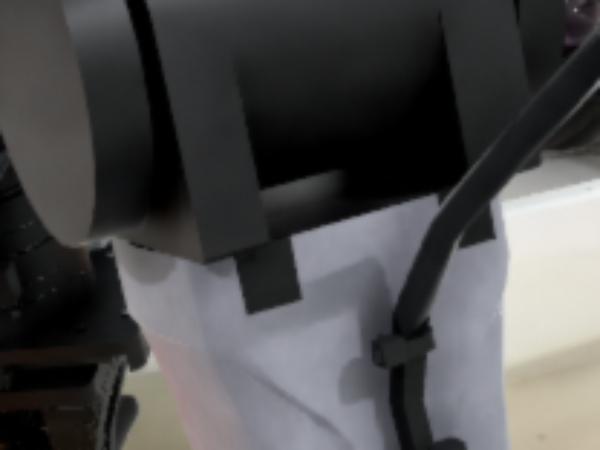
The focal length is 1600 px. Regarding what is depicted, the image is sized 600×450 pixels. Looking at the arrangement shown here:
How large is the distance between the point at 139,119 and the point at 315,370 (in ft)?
0.178

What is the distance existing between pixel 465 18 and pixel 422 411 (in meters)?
0.068

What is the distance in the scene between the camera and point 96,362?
0.557 metres

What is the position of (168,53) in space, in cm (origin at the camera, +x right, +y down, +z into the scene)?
(-2.1, -2.7, 25.2)

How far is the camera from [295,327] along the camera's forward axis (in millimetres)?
270

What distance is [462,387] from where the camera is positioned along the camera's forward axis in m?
0.287

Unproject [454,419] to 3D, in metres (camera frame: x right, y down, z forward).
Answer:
(0.027, 0.035, 0.285)

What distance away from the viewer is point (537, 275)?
0.786 meters

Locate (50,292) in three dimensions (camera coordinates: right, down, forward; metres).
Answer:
(-0.086, 0.023, 0.555)

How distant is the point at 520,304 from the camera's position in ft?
2.588

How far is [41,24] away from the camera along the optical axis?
0.845 ft

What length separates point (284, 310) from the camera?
10.60 inches

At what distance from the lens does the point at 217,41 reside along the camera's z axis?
25.5 centimetres

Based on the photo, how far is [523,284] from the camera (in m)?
0.785

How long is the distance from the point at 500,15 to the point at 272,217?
5.4 cm
